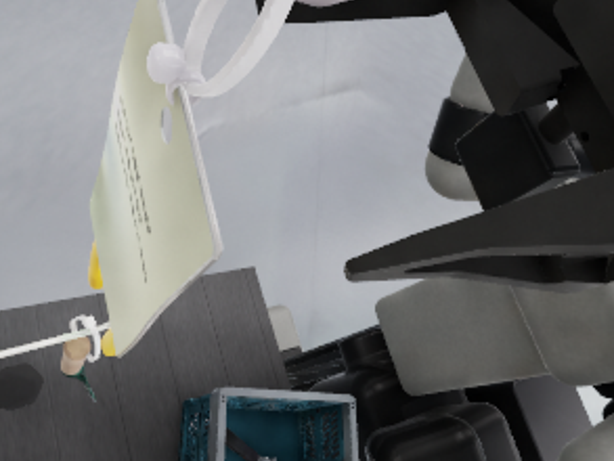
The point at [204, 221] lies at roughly 3.5 inches from the camera.
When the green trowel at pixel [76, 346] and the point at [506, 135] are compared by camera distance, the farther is the green trowel at pixel [76, 346].
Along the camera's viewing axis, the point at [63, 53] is 69.4 inches out.
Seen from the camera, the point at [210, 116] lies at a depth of 78.8 inches.
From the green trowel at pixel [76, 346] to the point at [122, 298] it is 7.2 inches.
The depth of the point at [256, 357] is 30.1 inches.
